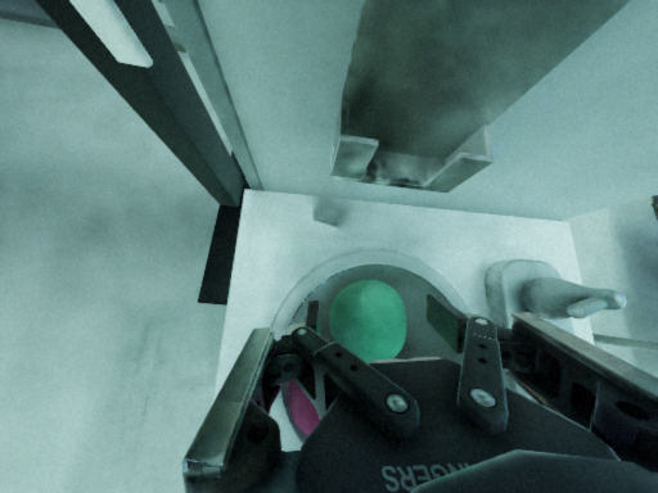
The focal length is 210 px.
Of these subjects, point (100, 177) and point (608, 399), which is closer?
point (608, 399)

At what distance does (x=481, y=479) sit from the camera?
30mm

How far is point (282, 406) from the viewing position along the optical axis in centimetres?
13.7

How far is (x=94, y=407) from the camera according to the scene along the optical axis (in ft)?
1.550

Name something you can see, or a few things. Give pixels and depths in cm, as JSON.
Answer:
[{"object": "panel", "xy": [202, 45], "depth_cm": 7.0}]

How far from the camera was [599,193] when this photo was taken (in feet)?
0.503

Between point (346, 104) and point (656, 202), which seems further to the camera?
point (656, 202)

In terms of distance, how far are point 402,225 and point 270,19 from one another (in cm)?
14.7

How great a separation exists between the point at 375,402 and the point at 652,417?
74mm

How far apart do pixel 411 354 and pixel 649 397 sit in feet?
0.503

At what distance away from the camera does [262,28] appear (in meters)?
0.066

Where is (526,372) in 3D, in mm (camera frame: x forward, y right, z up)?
(101, 95, -61)

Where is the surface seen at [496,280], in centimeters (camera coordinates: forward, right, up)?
(16.5, 13.1, -2.7)

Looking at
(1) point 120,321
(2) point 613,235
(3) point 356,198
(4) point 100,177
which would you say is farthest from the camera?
(2) point 613,235

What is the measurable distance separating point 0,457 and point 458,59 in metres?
0.945

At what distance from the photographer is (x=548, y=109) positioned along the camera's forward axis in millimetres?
89

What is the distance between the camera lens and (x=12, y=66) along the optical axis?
1.988 ft

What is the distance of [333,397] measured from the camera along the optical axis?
8.8 cm
